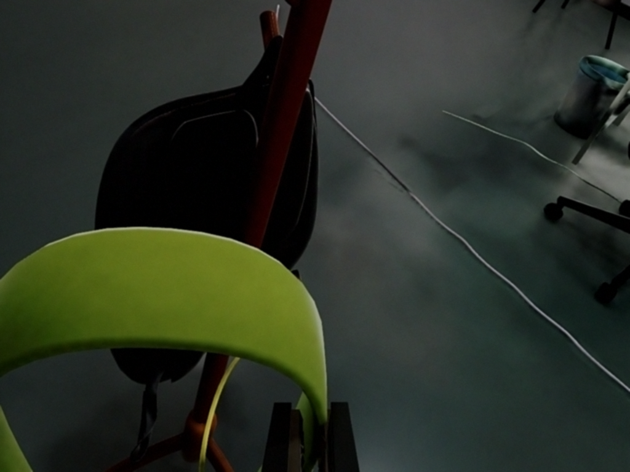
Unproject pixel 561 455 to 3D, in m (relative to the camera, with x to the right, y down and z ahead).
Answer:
(0.575, 0.513, 1.369)

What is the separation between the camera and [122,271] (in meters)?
0.098

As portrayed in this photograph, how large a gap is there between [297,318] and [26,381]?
121.7 cm

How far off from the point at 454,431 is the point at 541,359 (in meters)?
0.396

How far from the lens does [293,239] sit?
818mm

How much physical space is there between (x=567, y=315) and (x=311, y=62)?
1.483 metres

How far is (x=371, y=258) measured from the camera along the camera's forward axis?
5.554 ft

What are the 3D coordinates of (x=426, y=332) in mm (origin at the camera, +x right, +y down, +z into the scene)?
(293, 254, 1538)

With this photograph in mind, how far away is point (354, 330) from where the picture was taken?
4.850ft

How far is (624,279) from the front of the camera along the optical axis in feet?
5.810

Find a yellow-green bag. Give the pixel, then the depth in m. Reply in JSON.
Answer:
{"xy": [91, 287], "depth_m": 0.097}

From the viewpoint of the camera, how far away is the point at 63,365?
47.34 inches

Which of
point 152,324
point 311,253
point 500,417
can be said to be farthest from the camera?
point 311,253

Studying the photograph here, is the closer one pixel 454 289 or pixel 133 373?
pixel 133 373

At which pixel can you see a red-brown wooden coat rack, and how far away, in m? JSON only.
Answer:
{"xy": [298, 64], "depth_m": 0.521}

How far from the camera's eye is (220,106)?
61.9cm

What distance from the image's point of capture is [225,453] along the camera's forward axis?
115.8cm

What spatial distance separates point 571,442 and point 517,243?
71.6 cm

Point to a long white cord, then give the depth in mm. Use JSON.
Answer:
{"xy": [518, 290], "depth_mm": 1752}

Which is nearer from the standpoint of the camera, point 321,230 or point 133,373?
point 133,373
